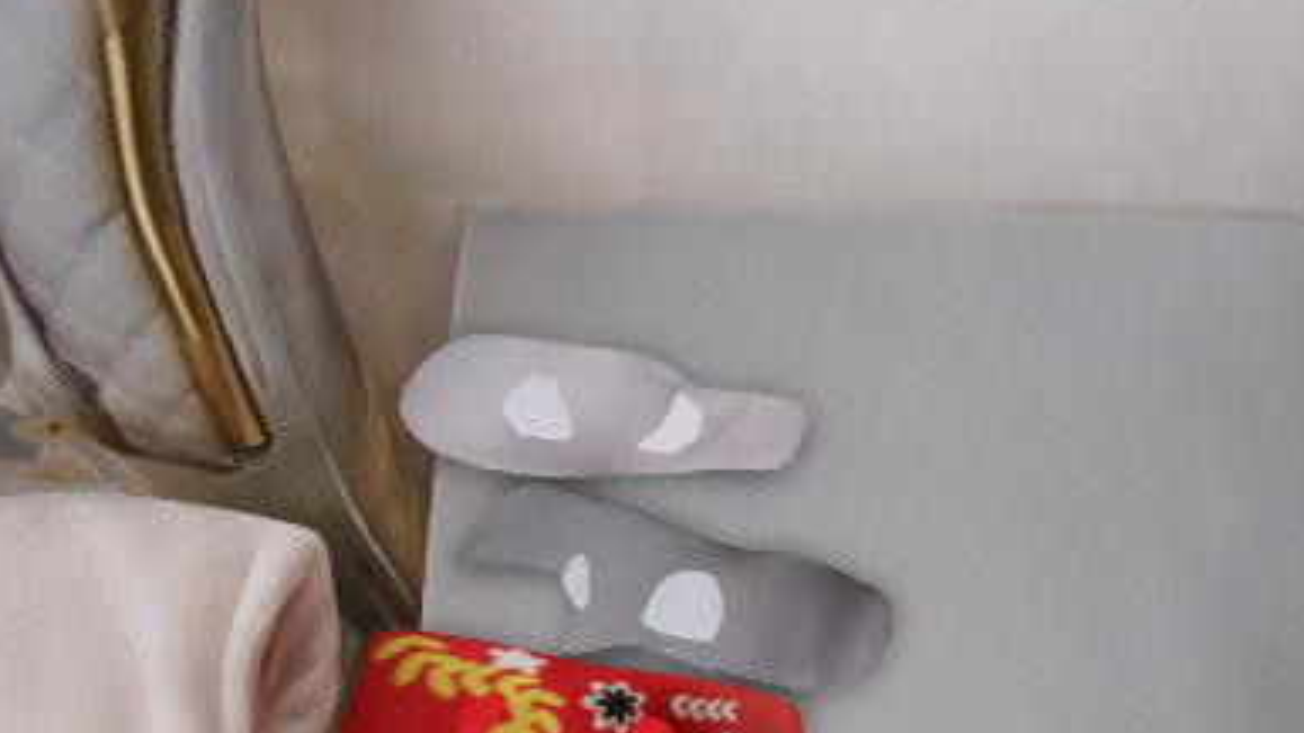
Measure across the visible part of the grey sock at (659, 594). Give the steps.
Actual size ≈ 16.2 cm
Edge pixels: (463, 542), (881, 653)
Apparent size = √((881 - 463)² + (653 - 542)²) = 432 px
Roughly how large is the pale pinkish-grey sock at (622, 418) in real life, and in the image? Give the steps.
Actual size ≈ 16.1 cm
Edge pixels: (405, 390), (799, 442)
Apparent size = √((799 - 405)² + (442 - 390)²) = 397 px
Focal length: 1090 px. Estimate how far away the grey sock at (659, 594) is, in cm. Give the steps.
Depth = focal length × actual size / apparent size = 1090 × 16.2 / 432 = 40.9 cm
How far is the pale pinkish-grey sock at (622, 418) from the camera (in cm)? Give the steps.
Depth = focal length × actual size / apparent size = 1090 × 16.1 / 397 = 44.2 cm
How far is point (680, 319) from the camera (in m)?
0.463
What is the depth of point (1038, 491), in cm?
42.1
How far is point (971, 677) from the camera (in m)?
0.381
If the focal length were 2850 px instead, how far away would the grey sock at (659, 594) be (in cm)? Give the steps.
Depth = focal length × actual size / apparent size = 2850 × 16.2 / 432 = 106.9 cm
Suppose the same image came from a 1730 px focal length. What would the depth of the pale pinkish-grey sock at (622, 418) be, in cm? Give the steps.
Depth = focal length × actual size / apparent size = 1730 × 16.1 / 397 = 70.2 cm
